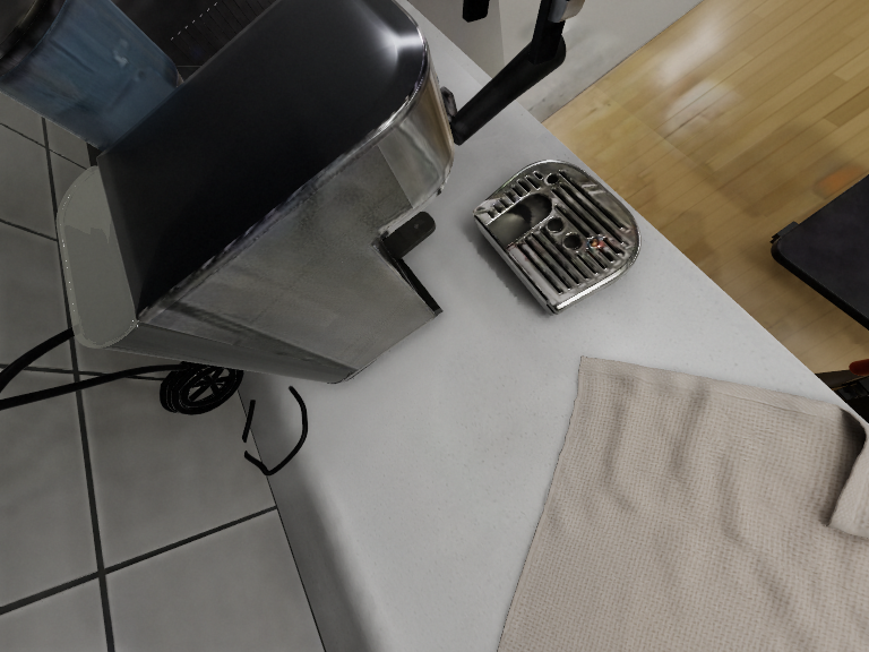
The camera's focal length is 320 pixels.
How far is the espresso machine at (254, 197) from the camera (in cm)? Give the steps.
Real span ≈ 27.6 cm
Opposite edges: (242, 370), (268, 6)
Apparent span = sqrt((268 - 242)^2 + (370 - 6)^2) = 365 px
Distance from the camera = focal length * real span / apparent span = 320 * 27.6 / 365 = 24.2 cm
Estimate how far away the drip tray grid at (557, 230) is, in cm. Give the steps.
Real span ≈ 12.9 cm
Opposite edges: (519, 263), (603, 192)
Apparent span = sqrt((603 - 519)^2 + (263 - 192)^2) = 110 px
Distance from the camera = focal length * real span / apparent span = 320 * 12.9 / 110 = 37.5 cm
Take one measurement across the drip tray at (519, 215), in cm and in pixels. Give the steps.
Real span ≈ 14.5 cm
Opposite edges: (513, 270), (609, 191)
Apparent span = sqrt((609 - 513)^2 + (270 - 191)^2) = 124 px
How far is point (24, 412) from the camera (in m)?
0.293
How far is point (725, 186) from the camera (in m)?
1.171
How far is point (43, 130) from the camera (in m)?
0.508
